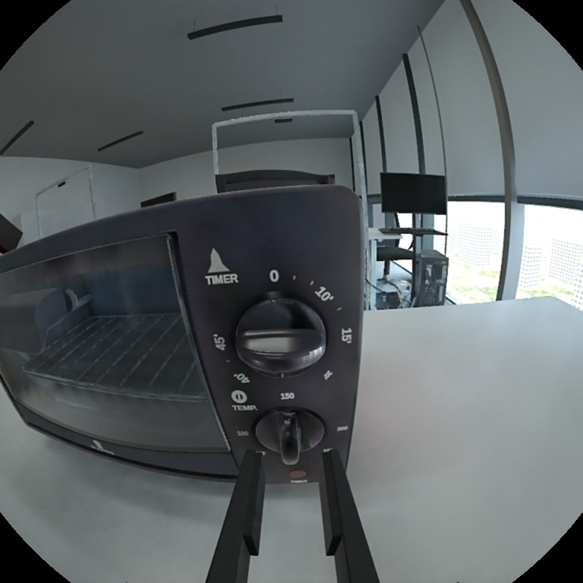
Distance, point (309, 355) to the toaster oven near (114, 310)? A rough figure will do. Roughly 9 cm.
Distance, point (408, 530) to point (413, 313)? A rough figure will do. Roughly 39 cm.
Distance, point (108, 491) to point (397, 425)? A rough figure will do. Roughly 27 cm.
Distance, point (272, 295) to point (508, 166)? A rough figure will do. Roughly 194 cm.
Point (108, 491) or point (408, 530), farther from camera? Point (108, 491).
